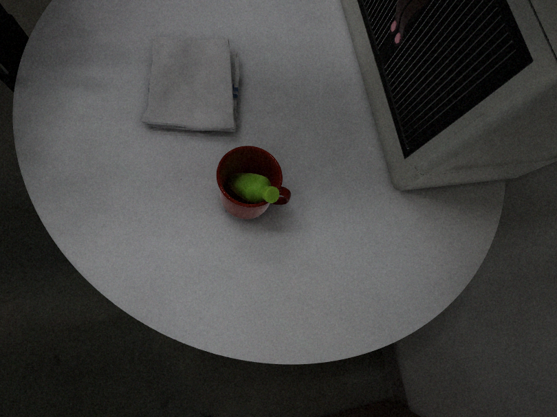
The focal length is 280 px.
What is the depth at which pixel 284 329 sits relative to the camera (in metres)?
0.405

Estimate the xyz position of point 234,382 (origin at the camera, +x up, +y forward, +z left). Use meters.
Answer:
(-0.670, 1.004, 0.166)

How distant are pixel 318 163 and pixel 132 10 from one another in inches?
17.29

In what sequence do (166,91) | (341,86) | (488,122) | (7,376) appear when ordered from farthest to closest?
(7,376) → (341,86) → (166,91) → (488,122)

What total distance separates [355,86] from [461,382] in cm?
86.1

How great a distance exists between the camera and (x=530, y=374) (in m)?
0.605

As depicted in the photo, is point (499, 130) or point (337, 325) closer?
point (499, 130)

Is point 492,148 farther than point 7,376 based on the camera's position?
No

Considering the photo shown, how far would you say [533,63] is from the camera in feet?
0.987

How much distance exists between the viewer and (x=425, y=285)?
47.4 cm

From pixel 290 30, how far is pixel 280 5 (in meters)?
0.065

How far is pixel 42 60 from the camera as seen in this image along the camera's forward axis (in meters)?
0.465

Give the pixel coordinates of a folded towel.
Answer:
[179, 102]

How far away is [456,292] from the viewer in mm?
482

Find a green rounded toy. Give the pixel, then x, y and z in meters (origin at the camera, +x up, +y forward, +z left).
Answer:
(252, 191), at (0.021, 0.375, 0.036)

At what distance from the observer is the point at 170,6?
1.809ft

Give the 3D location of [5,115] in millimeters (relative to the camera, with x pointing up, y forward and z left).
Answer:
(380, 1156, 1128)

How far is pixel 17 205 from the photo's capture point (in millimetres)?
1054

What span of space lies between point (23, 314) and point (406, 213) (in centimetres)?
127.6
